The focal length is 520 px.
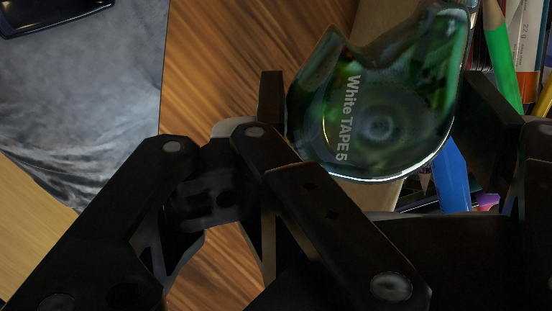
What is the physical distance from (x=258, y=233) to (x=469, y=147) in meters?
0.068

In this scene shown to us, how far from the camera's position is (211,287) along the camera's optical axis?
15.50 inches

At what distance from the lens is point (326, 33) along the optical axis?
15.1cm

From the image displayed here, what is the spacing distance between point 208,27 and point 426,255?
0.230 m

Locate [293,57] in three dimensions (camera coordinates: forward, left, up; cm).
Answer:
(31.0, -1.0, 5.8)

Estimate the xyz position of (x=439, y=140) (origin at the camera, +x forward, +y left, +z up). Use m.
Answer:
(0.159, -0.050, 0.004)

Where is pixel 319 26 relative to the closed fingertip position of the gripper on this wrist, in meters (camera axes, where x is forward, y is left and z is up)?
(0.133, 0.004, 0.056)

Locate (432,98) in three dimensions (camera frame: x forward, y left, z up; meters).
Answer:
(0.151, -0.045, 0.017)

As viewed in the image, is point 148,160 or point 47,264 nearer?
point 47,264

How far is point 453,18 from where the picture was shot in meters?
0.142

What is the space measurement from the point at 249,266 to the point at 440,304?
0.318 meters

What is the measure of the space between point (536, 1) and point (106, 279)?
0.265 metres

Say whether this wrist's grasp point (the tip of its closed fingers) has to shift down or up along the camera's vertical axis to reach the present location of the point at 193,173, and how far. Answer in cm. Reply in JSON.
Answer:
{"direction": "down", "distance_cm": 2.4}

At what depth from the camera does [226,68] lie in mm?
306

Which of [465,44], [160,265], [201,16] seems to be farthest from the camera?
[201,16]

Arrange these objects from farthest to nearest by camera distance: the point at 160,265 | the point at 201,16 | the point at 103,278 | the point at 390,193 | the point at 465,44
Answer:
the point at 201,16
the point at 390,193
the point at 465,44
the point at 160,265
the point at 103,278

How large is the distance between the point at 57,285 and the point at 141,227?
0.019 m

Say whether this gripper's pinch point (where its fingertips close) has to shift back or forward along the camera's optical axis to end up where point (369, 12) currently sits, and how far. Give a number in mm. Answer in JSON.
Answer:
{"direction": "forward", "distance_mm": 109}

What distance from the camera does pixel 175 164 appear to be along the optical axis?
0.362 ft

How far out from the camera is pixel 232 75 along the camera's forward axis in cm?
30.9

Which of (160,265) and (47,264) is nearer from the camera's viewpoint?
(47,264)

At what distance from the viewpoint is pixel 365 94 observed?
0.488 ft

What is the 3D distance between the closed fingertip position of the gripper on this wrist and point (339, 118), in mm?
22

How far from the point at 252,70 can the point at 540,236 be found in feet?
0.794

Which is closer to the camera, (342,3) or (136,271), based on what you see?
(136,271)

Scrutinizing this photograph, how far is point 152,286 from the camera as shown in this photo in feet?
0.263

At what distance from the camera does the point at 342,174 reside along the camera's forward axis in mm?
163
